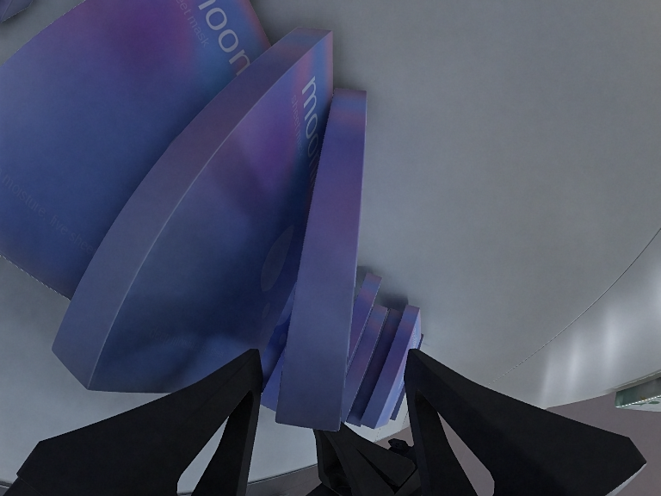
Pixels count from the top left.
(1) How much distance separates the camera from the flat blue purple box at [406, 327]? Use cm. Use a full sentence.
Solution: Measured from the camera, the flat blue purple box at [406, 327] is 33.3 cm away.
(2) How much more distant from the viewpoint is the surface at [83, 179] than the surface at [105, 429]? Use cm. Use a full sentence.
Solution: Measured from the camera, the surface at [83, 179] sits behind the surface at [105, 429] by 3.8 cm.
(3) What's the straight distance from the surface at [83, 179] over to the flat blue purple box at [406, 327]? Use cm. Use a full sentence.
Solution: Going straight from the surface at [83, 179] to the flat blue purple box at [406, 327] covers 33.7 cm.
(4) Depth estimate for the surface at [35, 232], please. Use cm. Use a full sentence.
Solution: Judging by eye, the surface at [35, 232] is 5.7 cm from the camera.
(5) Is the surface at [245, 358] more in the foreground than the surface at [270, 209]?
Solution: yes
